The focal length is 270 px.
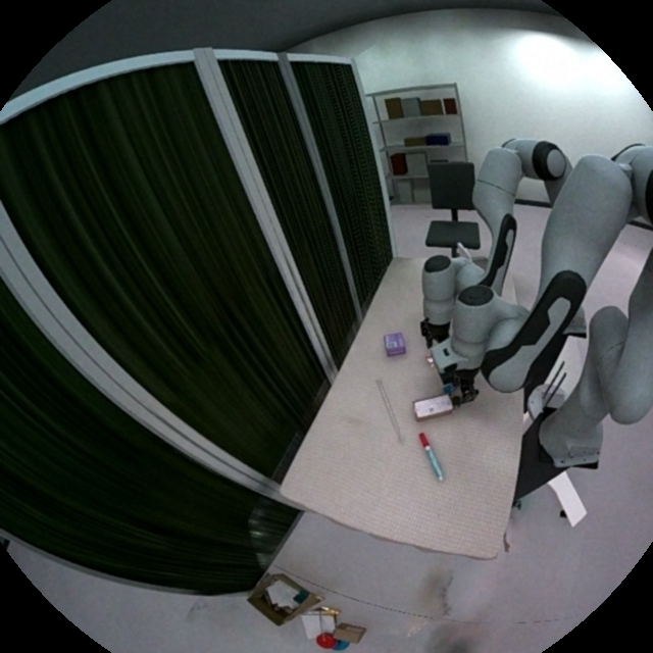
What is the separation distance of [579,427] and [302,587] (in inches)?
52.71

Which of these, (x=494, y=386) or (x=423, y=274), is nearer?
(x=494, y=386)

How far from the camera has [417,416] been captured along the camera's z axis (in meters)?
0.685

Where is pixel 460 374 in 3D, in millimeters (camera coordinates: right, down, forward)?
(310, 112, 564)

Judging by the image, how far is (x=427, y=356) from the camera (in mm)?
852

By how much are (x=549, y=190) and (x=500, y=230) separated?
0.273 meters

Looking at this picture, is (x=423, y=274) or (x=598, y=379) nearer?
(x=598, y=379)

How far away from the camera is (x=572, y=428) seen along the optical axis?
0.401m

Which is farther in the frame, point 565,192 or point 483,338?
point 483,338

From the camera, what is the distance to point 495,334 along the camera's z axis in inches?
16.65

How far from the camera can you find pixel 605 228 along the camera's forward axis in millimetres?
189

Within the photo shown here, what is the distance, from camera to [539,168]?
406mm

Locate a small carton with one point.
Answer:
(350,629)

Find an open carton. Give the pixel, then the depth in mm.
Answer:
(271, 611), 753 mm

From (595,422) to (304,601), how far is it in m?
1.269

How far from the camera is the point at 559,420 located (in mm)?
452

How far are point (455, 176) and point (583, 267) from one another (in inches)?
80.87

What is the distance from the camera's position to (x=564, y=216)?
23.6 centimetres

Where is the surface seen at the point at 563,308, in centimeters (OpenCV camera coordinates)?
(32.3, -2.4, 26.6)
